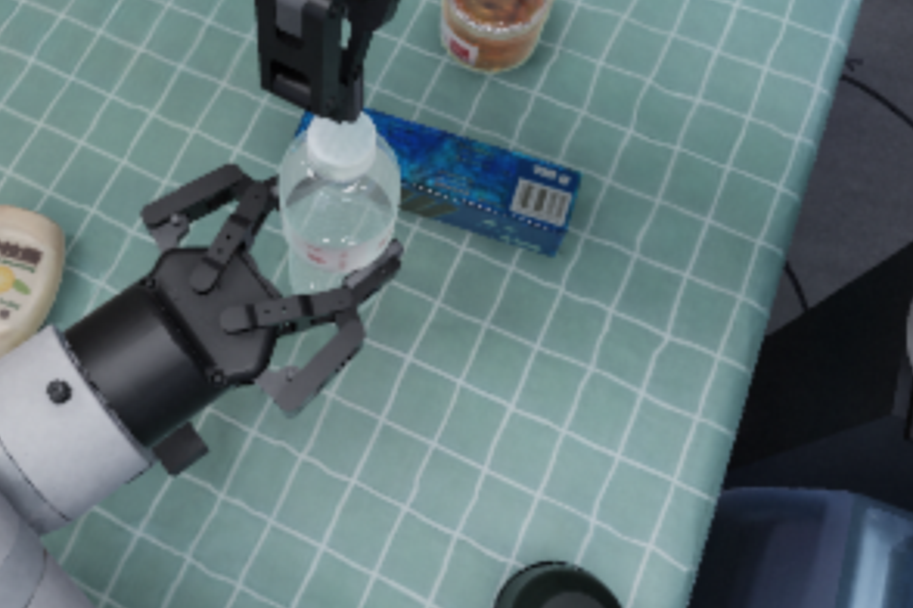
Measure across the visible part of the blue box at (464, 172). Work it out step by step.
Real size ≈ 6.4 cm
Opposite edges: (449, 223), (474, 140)
Size in pixels = sqrt((474 - 449)^2 + (223 - 140)^2) = 87 px
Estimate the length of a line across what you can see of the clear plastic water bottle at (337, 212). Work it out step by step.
Real size ≈ 5.6 cm
Opposite edges: (280, 212), (397, 212)
Size in pixels = 397 - 280 = 117 px
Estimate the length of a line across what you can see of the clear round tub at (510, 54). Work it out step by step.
Real size ≈ 7.1 cm
Opposite edges: (441, 37), (530, 54)
Size in pixels = sqrt((530 - 441)^2 + (54 - 37)^2) = 91 px
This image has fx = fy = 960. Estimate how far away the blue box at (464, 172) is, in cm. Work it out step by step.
Distance = focal length * real size / size in pixels = 960 * 6.4 / 87 = 70.6 cm
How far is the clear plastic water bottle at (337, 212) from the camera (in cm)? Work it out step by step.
Distance = focal length * real size / size in pixels = 960 * 5.6 / 117 = 45.9 cm
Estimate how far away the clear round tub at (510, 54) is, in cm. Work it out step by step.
Distance = focal length * real size / size in pixels = 960 * 7.1 / 91 = 74.9 cm
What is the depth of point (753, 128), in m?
0.741
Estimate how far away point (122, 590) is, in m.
0.640
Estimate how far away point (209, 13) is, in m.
0.800
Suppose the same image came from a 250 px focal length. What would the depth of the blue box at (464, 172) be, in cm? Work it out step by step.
Distance = focal length * real size / size in pixels = 250 * 6.4 / 87 = 18.4 cm
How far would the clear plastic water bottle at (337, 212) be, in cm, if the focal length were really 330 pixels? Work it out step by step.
Distance = focal length * real size / size in pixels = 330 * 5.6 / 117 = 15.8 cm
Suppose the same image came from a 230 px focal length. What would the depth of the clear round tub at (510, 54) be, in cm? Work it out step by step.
Distance = focal length * real size / size in pixels = 230 * 7.1 / 91 = 17.9 cm
